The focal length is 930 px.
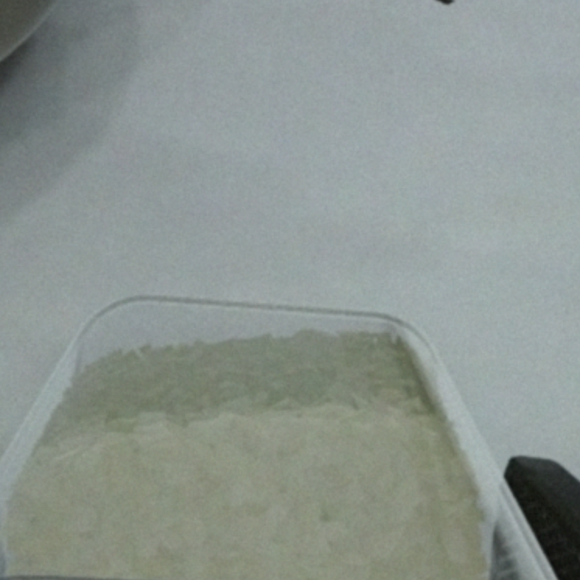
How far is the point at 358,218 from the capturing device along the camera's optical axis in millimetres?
231

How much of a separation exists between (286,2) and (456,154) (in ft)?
0.272

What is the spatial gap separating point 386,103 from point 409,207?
0.042m

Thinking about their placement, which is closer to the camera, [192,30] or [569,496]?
[569,496]

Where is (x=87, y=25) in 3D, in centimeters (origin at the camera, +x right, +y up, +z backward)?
(-6.0, 7.8, -27.8)

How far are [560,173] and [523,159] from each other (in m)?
0.010

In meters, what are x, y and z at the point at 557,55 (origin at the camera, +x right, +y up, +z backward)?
(0.081, 0.071, -0.282)

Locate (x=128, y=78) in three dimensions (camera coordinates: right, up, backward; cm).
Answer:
(-4.5, 5.9, -26.3)

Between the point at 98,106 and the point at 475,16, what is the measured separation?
122 mm

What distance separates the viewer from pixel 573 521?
0.338ft

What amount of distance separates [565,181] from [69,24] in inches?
5.91

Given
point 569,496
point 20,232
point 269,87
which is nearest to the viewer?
point 569,496

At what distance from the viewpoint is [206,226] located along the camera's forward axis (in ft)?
0.741

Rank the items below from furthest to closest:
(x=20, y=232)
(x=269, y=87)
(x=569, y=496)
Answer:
(x=269, y=87) → (x=20, y=232) → (x=569, y=496)

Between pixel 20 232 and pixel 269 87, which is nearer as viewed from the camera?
pixel 20 232

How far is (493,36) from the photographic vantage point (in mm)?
287

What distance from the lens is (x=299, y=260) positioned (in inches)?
8.67

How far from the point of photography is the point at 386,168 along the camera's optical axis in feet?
0.799

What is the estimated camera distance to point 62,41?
0.894 ft

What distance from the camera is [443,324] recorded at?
0.688 feet

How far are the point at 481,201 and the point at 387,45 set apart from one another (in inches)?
2.72

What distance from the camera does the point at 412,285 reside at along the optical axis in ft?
0.712

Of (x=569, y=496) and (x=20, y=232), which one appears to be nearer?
(x=569, y=496)
